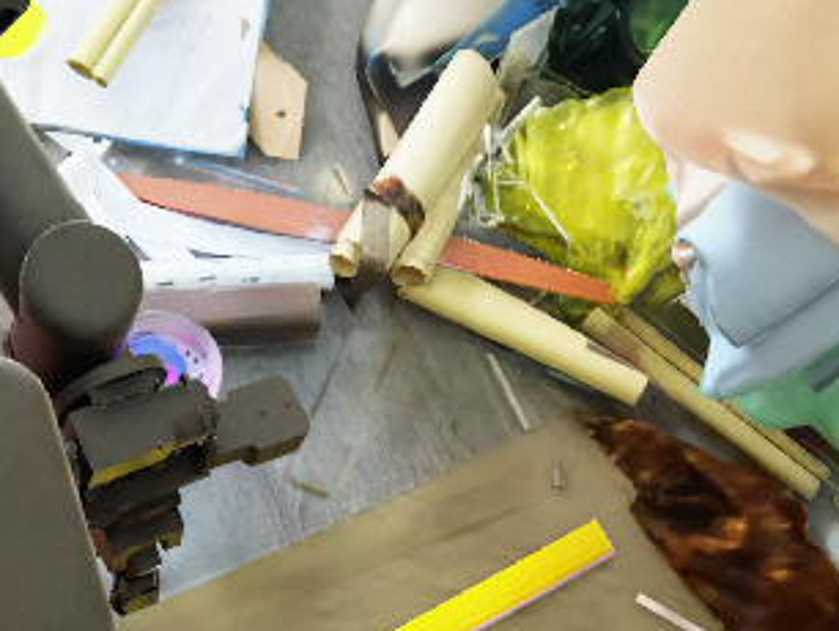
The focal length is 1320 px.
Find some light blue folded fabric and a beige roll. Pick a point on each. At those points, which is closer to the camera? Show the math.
Light blue folded fabric: pixel (780, 262), depth ≈ 92.0 cm
Beige roll: pixel (423, 187), depth ≈ 119.7 cm
Depths: 92.0 < 119.7
Answer: light blue folded fabric
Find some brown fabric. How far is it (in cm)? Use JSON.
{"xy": [684, 486], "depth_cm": 118.9}
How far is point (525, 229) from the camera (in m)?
1.270
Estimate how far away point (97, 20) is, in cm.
123.4
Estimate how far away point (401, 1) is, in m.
1.288
